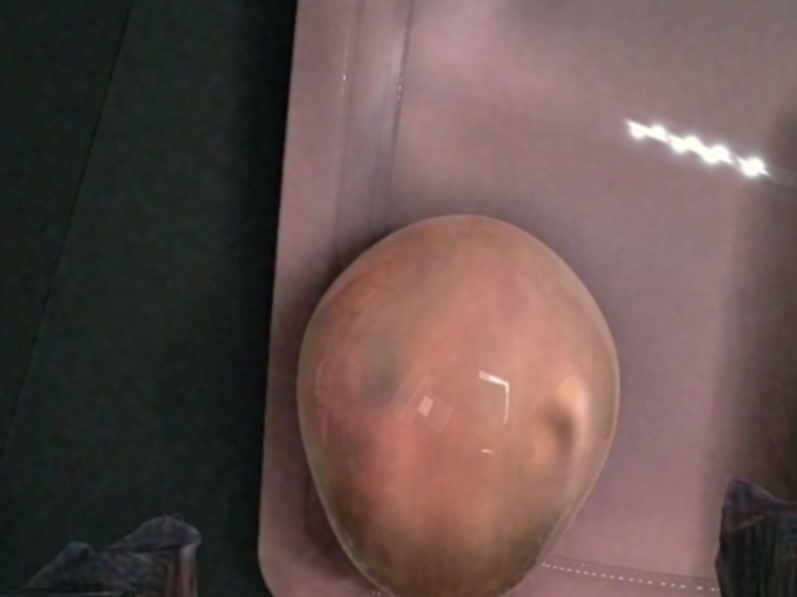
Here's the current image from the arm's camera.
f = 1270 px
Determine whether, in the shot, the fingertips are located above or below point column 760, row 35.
below
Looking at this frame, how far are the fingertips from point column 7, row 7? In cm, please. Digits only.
8.6
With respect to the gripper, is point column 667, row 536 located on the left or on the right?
right
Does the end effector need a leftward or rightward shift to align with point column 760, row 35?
right
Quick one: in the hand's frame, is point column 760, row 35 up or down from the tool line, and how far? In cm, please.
4.8 up
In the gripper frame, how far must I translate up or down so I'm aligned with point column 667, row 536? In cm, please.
3.0 down
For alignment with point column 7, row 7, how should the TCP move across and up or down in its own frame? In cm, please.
5.4 left, 5.2 up
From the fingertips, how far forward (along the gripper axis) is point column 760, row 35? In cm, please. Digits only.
3.8
